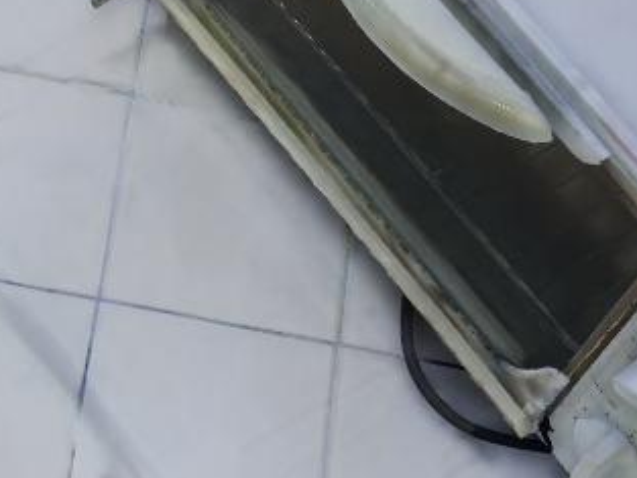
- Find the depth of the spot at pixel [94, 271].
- 36.6 inches.
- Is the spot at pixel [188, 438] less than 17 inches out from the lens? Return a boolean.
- False
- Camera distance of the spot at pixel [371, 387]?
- 36.7 inches.
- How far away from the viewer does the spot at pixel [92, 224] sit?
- 37.0 inches.
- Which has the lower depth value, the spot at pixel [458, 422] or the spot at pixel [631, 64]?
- The spot at pixel [631, 64].
